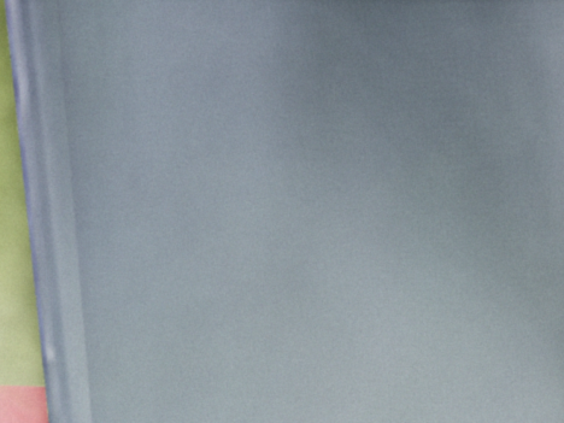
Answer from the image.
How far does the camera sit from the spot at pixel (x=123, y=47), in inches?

3.2 in

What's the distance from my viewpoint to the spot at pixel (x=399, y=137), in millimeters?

83 mm

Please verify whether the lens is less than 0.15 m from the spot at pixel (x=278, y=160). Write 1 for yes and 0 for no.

1

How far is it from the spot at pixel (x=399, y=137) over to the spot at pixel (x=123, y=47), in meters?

0.033 m

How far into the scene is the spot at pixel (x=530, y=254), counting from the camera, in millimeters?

86 mm

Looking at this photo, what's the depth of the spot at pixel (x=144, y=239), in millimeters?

87 mm

